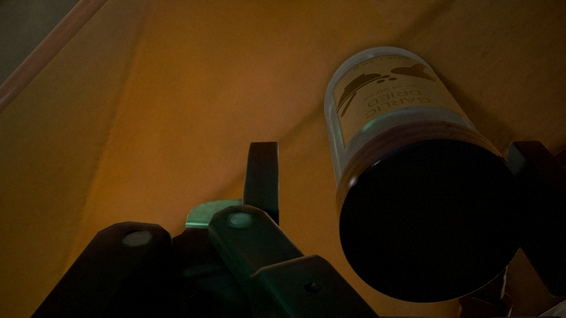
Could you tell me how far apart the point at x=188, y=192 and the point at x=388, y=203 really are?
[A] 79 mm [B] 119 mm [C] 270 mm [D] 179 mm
B

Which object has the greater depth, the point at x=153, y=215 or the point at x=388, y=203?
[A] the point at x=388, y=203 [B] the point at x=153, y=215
B

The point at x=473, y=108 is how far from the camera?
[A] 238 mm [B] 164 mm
A

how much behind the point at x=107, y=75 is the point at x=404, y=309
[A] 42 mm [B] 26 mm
A

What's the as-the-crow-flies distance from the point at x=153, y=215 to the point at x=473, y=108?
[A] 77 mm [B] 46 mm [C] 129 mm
C

